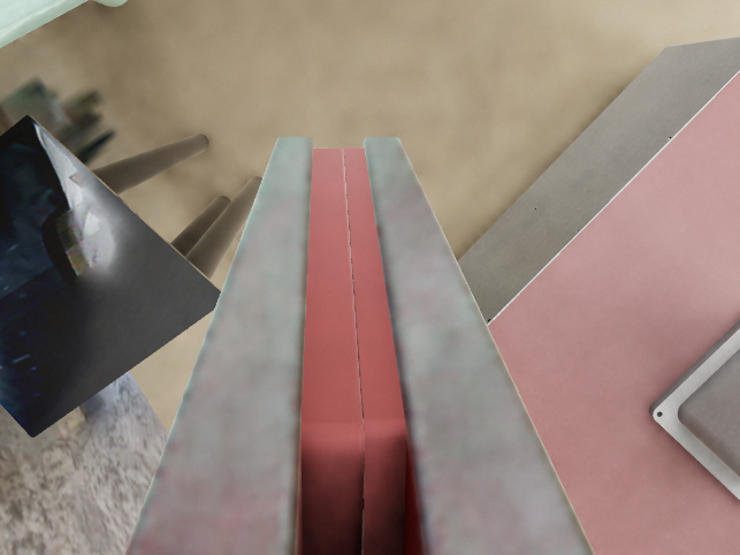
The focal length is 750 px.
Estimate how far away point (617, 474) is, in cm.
84.4
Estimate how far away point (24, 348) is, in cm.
40.0
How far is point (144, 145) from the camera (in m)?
1.049
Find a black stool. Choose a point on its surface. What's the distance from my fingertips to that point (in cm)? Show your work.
Where the fingertips would meet: at (337, 243), depth ~ 7.7 cm
Black stool: at (43, 314), depth ~ 41.4 cm
Forward = object depth - fingertip depth = 41.4 - 7.7 = 33.7 cm
Right of the fingertips ~ -17.2 cm
Down from the fingertips ~ 4.1 cm
Total distance = sqrt(forward**2 + right**2 + down**2) = sqrt(33.7**2 + (-17.2)**2 + 4.1**2) = 38.1 cm
